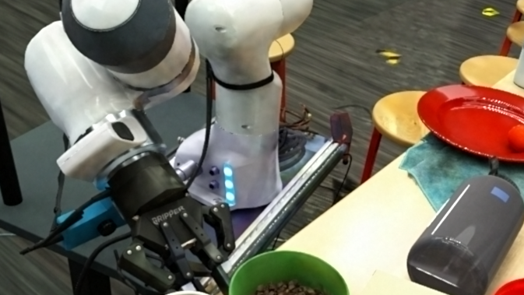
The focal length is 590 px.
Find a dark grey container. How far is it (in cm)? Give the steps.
Location: (475, 210)
Edge pixels: (434, 217), (505, 256)
Apparent size = √((505 − 434)² + (256 − 217)²) = 81 px
Physical size ≈ 9.1 cm
Depth = focal length × physical size / apparent size = 590 × 9.1 / 81 = 66.3 cm
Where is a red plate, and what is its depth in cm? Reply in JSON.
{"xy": [488, 108], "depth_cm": 108.9}
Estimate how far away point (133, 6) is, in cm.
53.8
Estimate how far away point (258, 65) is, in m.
0.903
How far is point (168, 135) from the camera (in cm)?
125.4
